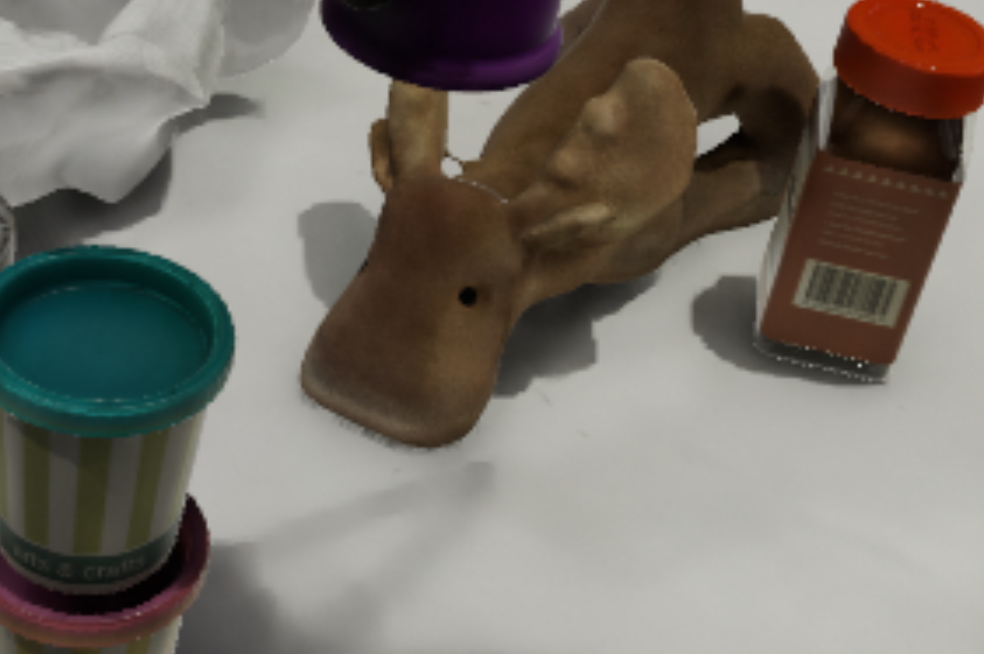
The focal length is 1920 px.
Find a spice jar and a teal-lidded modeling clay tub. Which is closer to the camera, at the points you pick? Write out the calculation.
Spice jar: pixel (873, 166), depth ≈ 53.4 cm
Teal-lidded modeling clay tub: pixel (110, 536), depth ≈ 37.2 cm
Compare the depths: 37.2 < 53.4
Answer: teal-lidded modeling clay tub
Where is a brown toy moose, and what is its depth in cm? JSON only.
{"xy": [607, 159], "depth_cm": 52.2}
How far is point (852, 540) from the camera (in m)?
0.52
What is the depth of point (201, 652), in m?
0.45
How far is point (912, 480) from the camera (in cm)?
54.1
